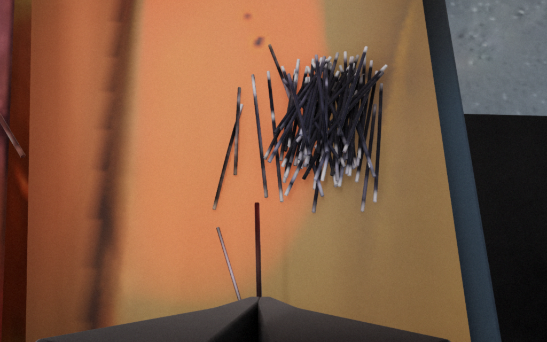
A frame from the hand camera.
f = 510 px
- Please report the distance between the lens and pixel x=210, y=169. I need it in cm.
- 18.9 centimeters
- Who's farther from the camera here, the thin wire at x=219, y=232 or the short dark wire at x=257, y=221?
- The thin wire
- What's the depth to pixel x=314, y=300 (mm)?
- 167 millimeters
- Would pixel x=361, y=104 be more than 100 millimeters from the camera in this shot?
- Yes
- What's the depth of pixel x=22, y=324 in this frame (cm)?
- 13.6 centimeters
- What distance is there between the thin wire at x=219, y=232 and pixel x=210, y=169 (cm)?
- 2.6 centimeters
